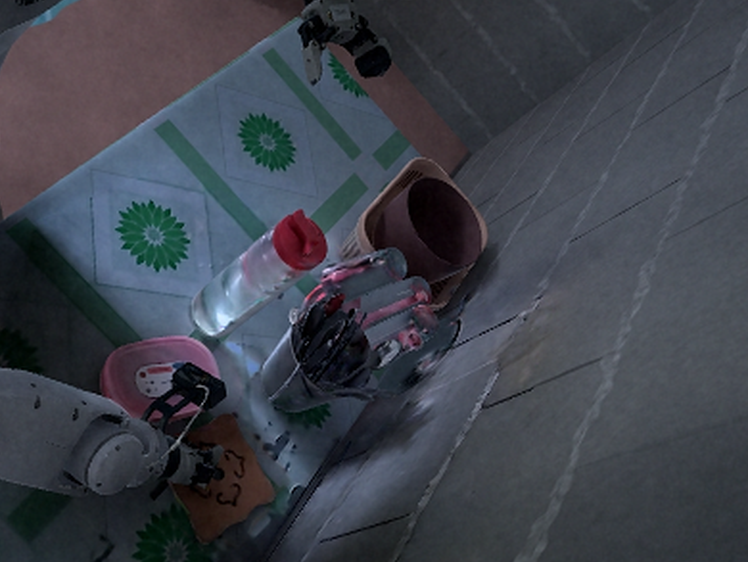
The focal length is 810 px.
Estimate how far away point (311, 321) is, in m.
1.11
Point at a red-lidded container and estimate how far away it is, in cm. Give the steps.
Pixel: (261, 261)
Endpoints: (226, 266), (260, 308)
Size in pixels = √((260 − 226)² + (308 − 266)²) = 54 px
True size ≈ 7.5 cm
Depth = focal length × true size / size in pixels = 810 × 7.5 / 54 = 112.5 cm
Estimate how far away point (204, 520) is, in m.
1.09
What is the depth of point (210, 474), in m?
1.04
